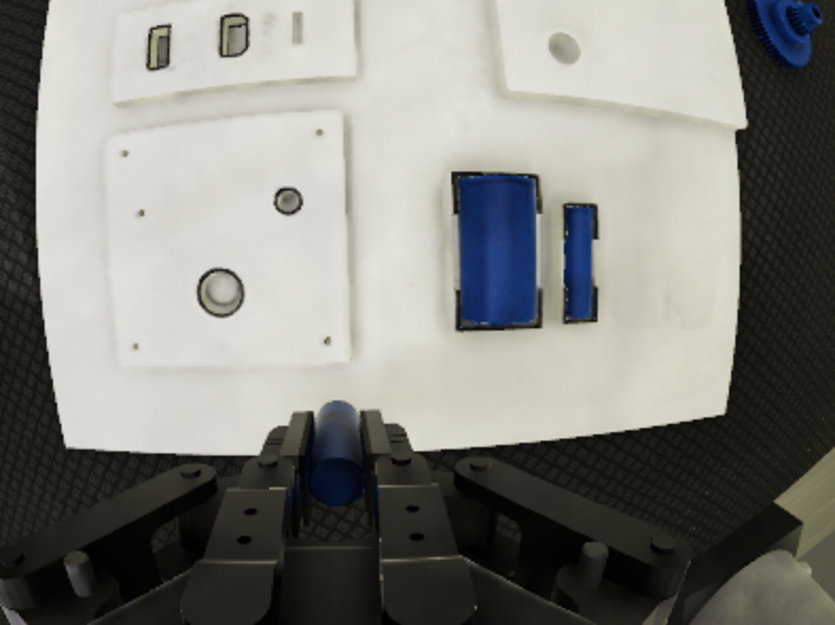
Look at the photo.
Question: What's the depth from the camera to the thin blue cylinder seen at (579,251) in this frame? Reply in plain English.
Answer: 193 mm from the camera.

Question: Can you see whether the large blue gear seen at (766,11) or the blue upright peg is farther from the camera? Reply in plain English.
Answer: My answer is the large blue gear.

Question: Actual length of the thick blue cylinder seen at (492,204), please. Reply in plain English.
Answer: 58 mm or so.

